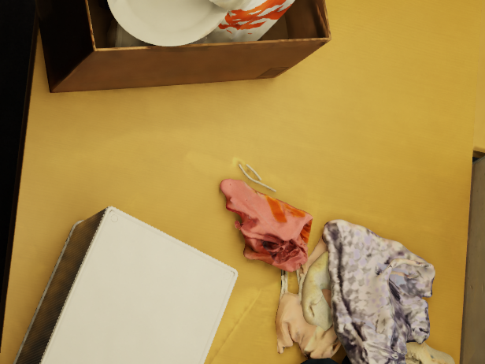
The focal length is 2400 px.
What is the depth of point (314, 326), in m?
4.504
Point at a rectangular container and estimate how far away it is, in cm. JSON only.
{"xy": [124, 306], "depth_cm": 422.3}
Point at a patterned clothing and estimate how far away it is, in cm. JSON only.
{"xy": [383, 313], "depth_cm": 444.1}
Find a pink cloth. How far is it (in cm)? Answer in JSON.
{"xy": [261, 222], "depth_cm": 447.5}
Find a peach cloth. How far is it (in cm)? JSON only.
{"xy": [286, 316], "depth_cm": 449.0}
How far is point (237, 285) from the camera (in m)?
4.495
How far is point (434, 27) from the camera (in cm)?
480.3
